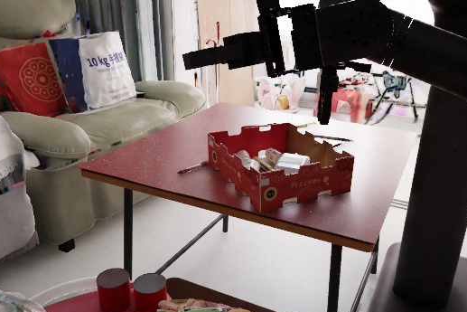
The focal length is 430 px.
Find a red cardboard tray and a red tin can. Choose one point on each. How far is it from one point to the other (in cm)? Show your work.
Red cardboard tray: at (269, 193), depth ≈ 92.4 cm
Red tin can: at (109, 297), depth ≈ 88.9 cm
Offset across the image ≈ 39.4 cm
Depth offset = 92.4 − 88.9 = 3.5 cm
Distance = √(offset across the image² + depth offset²) = √(39.4² + 3.5²) = 39.6 cm
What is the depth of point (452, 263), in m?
1.055
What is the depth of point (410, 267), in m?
1.102
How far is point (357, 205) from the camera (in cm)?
97.8
